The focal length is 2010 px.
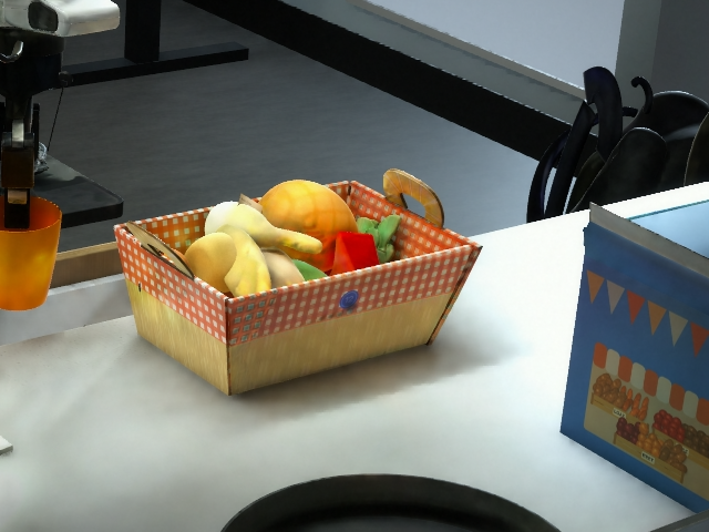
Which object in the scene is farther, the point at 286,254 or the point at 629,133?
the point at 629,133

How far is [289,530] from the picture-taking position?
1.45 metres

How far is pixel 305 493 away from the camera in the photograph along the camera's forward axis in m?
1.46

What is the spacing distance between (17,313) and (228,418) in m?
0.42

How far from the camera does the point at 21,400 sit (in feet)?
5.33

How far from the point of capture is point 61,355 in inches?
67.22

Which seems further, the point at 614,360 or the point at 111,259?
the point at 111,259

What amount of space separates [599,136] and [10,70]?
3.510 feet

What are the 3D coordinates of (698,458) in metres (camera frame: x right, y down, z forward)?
(0.261, 0.146, 1.522)

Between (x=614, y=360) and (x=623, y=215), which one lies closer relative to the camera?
(x=614, y=360)

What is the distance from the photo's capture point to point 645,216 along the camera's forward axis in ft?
5.28

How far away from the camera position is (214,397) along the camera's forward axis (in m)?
1.66

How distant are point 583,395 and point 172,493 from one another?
13.56 inches

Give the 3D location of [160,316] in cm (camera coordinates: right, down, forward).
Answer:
(-16.5, 4.3, 170.6)

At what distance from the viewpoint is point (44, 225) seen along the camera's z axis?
5.719 feet

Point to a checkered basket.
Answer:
(380, 320)

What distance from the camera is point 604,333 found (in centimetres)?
158.0

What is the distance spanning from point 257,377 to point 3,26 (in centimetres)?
35.7
